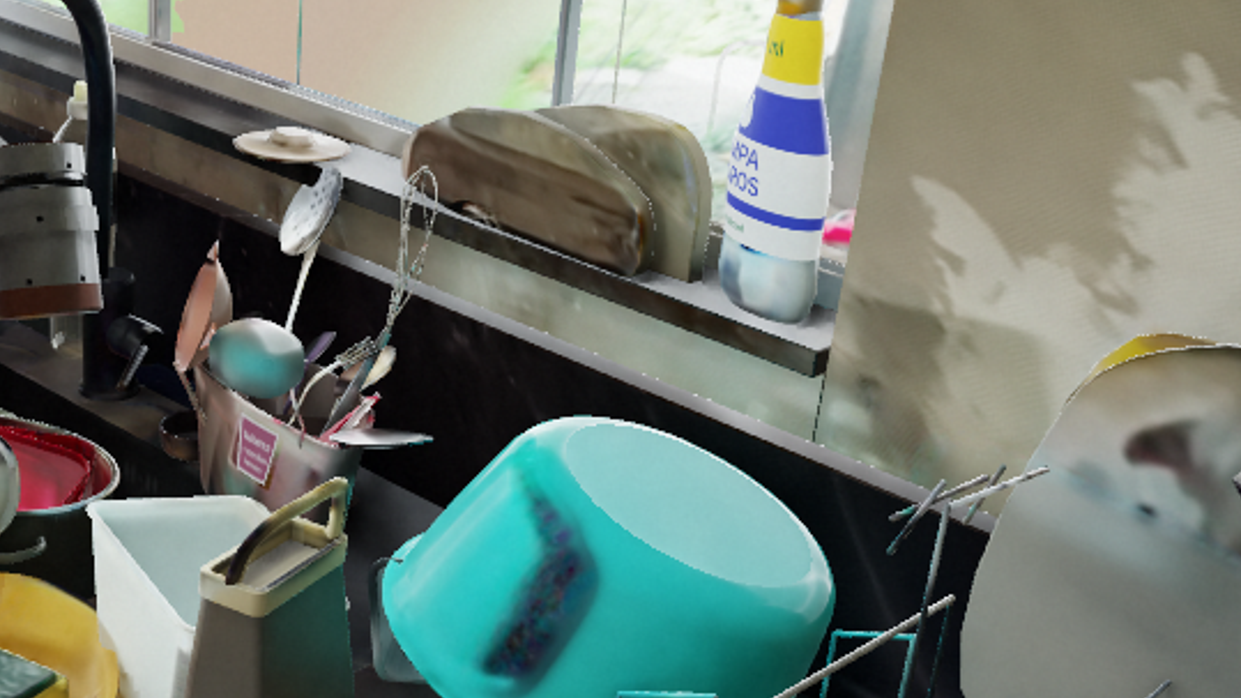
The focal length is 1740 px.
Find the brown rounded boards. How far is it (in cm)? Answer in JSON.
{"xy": [512, 169], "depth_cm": 130.5}
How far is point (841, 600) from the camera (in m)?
1.174
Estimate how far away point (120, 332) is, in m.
1.519
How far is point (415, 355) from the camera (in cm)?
140.0
